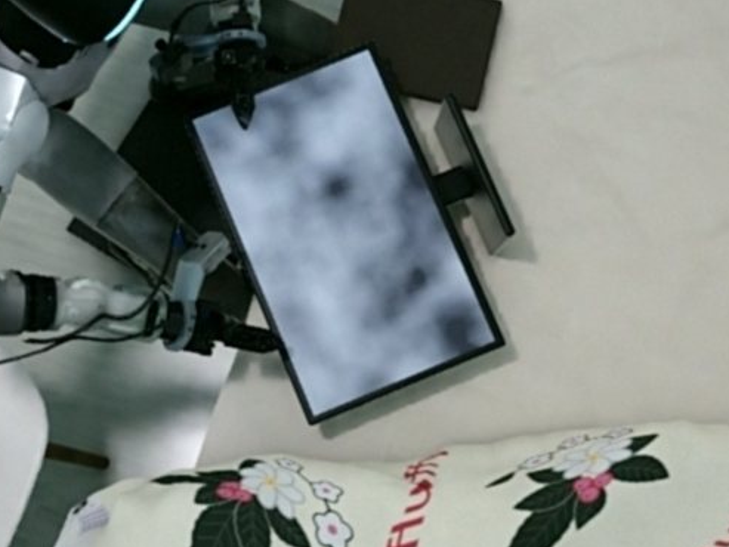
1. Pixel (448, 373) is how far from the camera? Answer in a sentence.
The camera sees pixel (448, 373) at a depth of 1.79m.
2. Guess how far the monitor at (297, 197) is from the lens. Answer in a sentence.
The monitor at (297, 197) lies at roughly 1.72m from the camera.
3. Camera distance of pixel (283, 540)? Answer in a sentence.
The distance from the camera to pixel (283, 540) comes out to 1.67m.
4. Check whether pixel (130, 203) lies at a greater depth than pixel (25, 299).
yep
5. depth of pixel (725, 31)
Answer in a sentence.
In camera coordinates, pixel (725, 31) has a depth of 1.87m.
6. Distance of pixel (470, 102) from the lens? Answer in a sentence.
The camera sees pixel (470, 102) at a depth of 1.83m.
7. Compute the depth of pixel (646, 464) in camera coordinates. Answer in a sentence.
The distance from the camera to pixel (646, 464) comes out to 1.68m.
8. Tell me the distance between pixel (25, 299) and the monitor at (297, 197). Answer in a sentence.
The direct distance between pixel (25, 299) and the monitor at (297, 197) works out to 0.37m.
